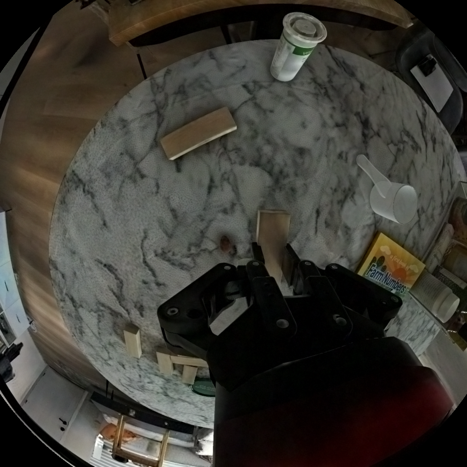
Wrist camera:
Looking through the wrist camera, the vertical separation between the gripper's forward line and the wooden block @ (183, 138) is 10.3 centimetres up.
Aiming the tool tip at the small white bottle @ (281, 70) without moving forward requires 1.6 centimetres to the right and 17.5 centimetres up.
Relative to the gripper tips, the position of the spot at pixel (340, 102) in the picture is higher.
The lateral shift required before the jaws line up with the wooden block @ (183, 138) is 8.1 centimetres to the left.
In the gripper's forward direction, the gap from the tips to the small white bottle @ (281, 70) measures 3.3 centimetres.
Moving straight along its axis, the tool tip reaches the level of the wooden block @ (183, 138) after 4.0 centimetres.
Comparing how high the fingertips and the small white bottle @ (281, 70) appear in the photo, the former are lower.
